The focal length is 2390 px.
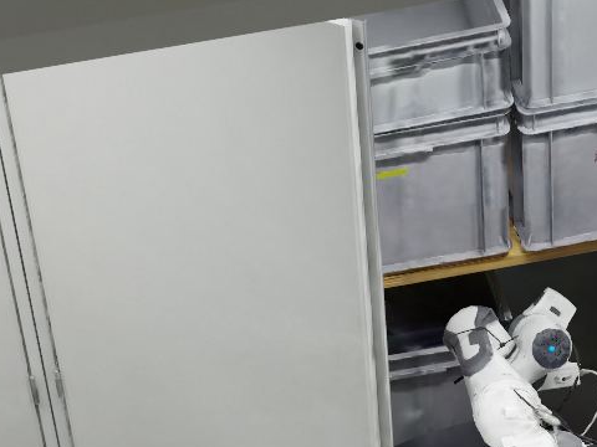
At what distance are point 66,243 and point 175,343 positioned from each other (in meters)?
0.245

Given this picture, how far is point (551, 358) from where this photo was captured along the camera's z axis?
4.038 m

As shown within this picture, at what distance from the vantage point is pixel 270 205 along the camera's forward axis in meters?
3.626

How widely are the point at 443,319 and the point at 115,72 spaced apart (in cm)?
106.8

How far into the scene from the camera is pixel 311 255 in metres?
3.651

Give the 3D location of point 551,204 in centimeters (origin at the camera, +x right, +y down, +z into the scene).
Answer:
(43.9, -3.3, 415.5)

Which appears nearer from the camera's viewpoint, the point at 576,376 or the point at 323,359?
the point at 323,359

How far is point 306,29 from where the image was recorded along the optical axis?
3.360m

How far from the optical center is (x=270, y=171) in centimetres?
358.0

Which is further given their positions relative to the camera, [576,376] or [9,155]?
[576,376]

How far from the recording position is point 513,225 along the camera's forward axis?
4.296 m

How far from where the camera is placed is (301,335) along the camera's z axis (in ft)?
12.408

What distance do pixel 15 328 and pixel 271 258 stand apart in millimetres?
598

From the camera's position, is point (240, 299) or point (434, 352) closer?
point (240, 299)

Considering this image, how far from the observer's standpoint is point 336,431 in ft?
12.761

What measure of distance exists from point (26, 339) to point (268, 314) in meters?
0.527

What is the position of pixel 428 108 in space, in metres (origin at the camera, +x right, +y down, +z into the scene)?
(0.217, -0.192, 4.001)

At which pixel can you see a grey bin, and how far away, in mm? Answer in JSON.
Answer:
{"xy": [586, 155], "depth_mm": 4116}
